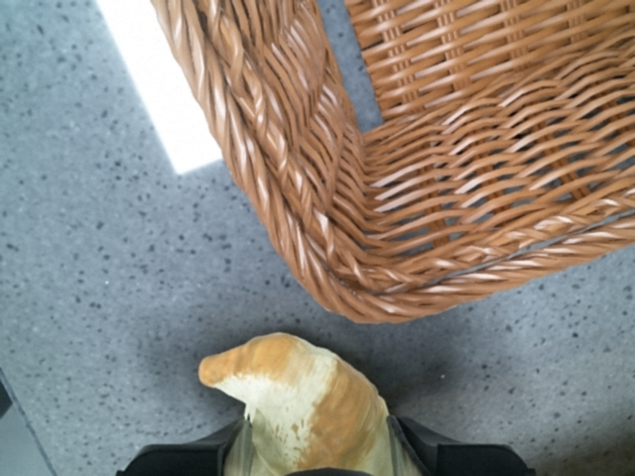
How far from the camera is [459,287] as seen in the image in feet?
0.45

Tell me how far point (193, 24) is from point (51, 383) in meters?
0.16

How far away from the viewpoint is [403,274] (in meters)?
0.14

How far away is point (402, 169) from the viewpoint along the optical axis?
17.0cm

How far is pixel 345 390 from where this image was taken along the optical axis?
18.2 cm

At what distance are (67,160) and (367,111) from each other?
0.10 metres

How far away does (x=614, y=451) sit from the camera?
0.26 m

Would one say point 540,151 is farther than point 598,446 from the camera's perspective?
No

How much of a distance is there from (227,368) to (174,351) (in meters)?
0.03

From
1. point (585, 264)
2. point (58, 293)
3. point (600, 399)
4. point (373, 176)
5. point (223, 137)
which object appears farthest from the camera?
point (600, 399)

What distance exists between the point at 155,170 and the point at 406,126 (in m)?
0.09

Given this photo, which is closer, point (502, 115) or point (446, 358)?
point (502, 115)

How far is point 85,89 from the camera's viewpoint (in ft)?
0.56

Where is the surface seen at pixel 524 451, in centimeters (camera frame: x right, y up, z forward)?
(9.9, -10.2, 24.7)

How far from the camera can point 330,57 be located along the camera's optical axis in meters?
0.17

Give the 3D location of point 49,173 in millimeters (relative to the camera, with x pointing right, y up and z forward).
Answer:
(-92, 22, 177)

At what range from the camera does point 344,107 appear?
16.7cm
